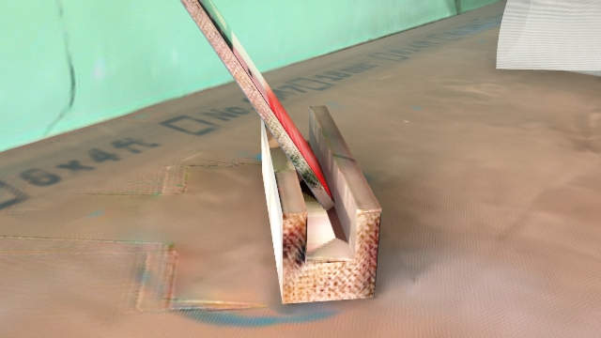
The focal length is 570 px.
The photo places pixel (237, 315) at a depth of 32 cm.
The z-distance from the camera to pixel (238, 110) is 66 cm.
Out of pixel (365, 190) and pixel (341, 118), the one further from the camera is pixel (341, 118).
